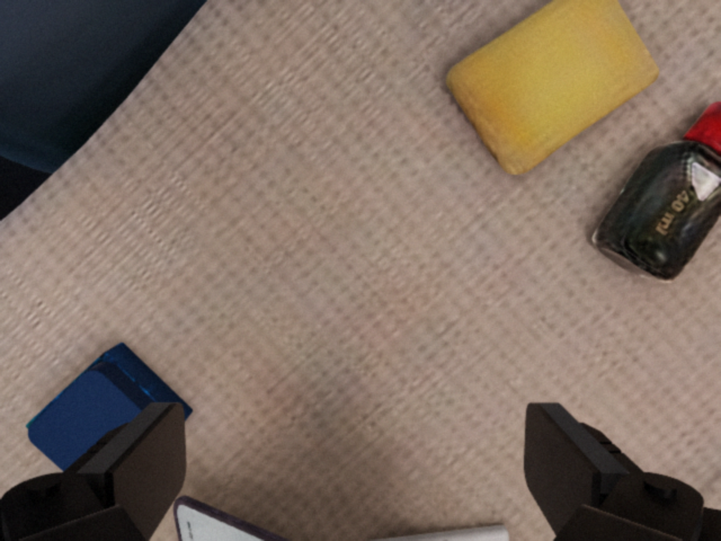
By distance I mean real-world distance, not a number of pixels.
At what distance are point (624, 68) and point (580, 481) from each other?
27.2 cm

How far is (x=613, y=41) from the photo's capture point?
0.293 m

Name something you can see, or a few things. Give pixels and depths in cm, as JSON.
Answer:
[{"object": "dark bottle", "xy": [688, 186], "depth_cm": 29.6}, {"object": "yellow sponge", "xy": [557, 98], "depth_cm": 29.6}]

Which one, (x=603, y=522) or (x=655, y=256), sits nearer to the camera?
(x=603, y=522)

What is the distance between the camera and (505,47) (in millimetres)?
293

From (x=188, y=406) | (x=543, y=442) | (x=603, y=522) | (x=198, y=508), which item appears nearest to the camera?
(x=603, y=522)

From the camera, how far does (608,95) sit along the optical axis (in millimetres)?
297

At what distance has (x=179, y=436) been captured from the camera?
127 mm

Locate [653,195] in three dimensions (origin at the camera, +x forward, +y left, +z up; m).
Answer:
(0.296, -0.166, 0.042)

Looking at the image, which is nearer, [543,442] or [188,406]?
[543,442]

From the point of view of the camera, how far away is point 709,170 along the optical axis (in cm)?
29.6

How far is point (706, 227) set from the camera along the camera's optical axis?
0.299 m

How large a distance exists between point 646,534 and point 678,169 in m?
0.284

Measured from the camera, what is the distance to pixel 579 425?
11.3 centimetres

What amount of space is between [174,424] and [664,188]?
0.288m

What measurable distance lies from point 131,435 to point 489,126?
0.832 ft

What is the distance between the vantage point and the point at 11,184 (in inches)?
21.73

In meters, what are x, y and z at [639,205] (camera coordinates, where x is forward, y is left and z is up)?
(0.298, -0.159, 0.037)
